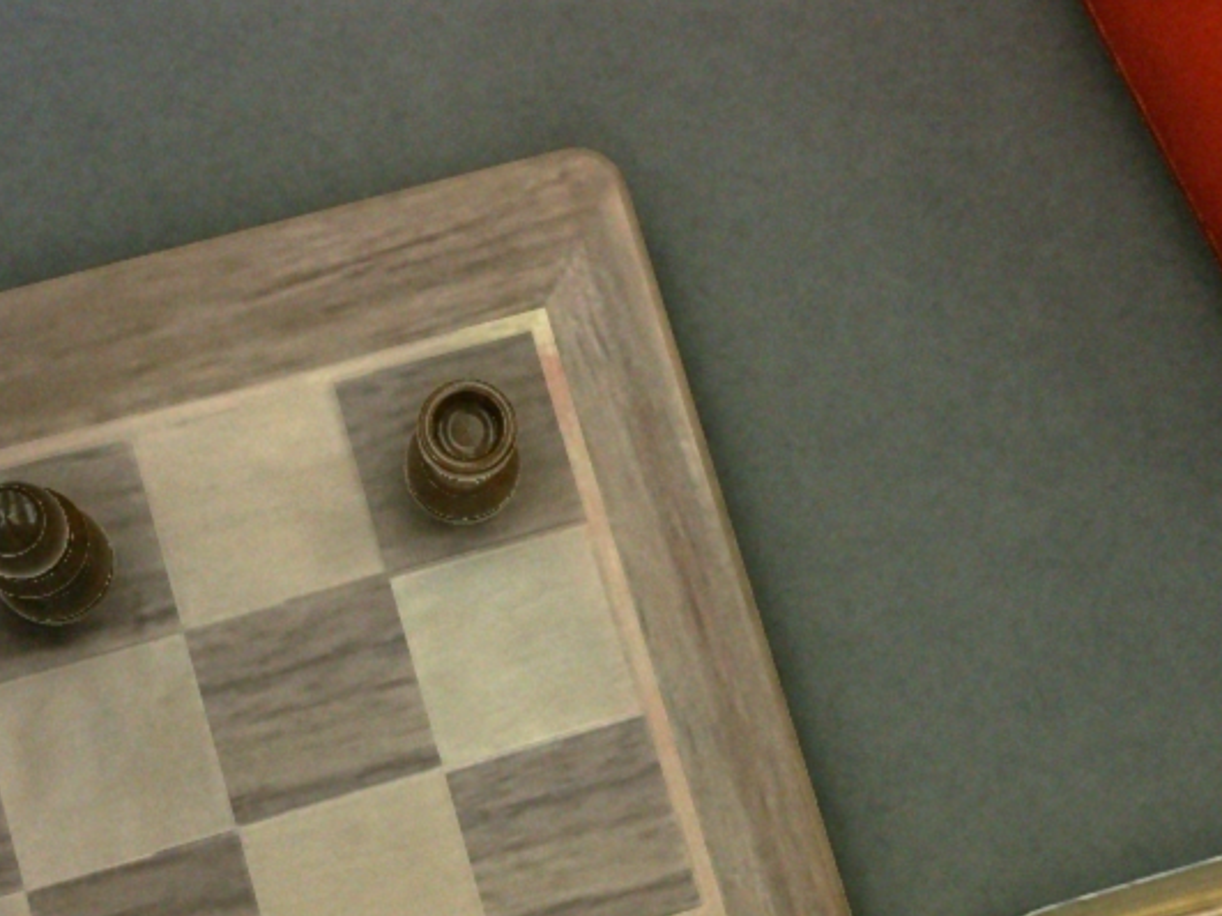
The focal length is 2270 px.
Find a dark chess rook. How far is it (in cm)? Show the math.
Location: (463, 486)
Edges: (405, 452), (520, 452)
Size in the image = 520 − 405 = 115 px
True size ≈ 1.7 cm
Depth = focal length × true size ÷ size in the image = 2270 × 1.7 ÷ 115 = 33.6 cm
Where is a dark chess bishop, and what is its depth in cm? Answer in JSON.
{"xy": [74, 562], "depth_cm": 30.6}
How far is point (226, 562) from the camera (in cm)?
33.3
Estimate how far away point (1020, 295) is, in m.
0.38
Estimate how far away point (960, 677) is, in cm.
37.0
